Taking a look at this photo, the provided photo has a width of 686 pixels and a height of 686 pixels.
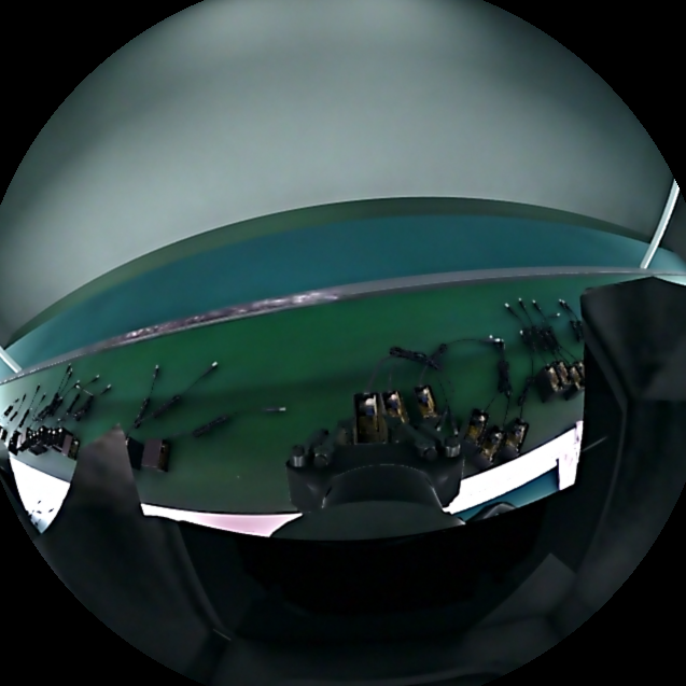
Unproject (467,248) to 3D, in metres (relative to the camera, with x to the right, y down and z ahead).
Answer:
(0.346, -0.262, 0.614)

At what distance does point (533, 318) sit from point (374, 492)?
546mm

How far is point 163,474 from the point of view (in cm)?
29.4

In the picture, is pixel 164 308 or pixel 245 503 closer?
pixel 245 503

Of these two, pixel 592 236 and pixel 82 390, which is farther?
pixel 592 236

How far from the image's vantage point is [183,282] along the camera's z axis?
0.63 meters

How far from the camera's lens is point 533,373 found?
1.167 feet

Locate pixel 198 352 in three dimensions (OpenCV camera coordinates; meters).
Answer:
(-0.286, 0.019, 0.449)

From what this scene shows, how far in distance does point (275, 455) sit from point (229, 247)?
0.68 m

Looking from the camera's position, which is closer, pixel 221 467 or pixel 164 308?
pixel 221 467

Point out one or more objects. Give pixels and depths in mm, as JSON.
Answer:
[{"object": "adapter", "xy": [559, 364], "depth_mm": 324}, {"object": "white rail", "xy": [492, 484], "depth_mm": 247}]

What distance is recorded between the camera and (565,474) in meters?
0.23

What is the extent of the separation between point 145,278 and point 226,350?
599mm

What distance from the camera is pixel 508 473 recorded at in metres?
0.25

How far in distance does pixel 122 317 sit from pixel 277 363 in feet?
1.96

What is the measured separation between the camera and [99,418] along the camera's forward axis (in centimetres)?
35.5

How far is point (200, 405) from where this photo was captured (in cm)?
37.3

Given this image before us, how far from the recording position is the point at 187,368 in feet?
1.40
